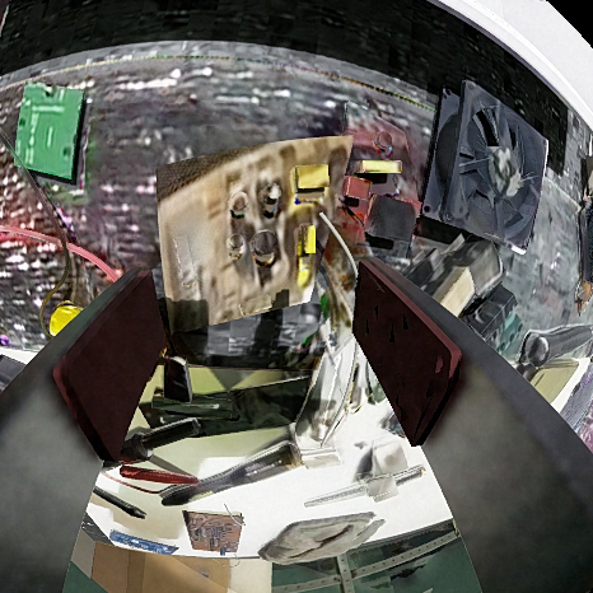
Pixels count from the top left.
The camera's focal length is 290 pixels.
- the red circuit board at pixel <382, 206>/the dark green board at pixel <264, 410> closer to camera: the red circuit board
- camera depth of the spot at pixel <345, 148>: 0.125 m
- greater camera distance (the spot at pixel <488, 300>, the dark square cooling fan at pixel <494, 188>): the spot at pixel <488, 300>
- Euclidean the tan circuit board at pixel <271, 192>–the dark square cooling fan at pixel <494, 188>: 0.123 m
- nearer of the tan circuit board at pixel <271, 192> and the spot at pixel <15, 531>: the spot at pixel <15, 531>
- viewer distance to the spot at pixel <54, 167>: 0.099 m
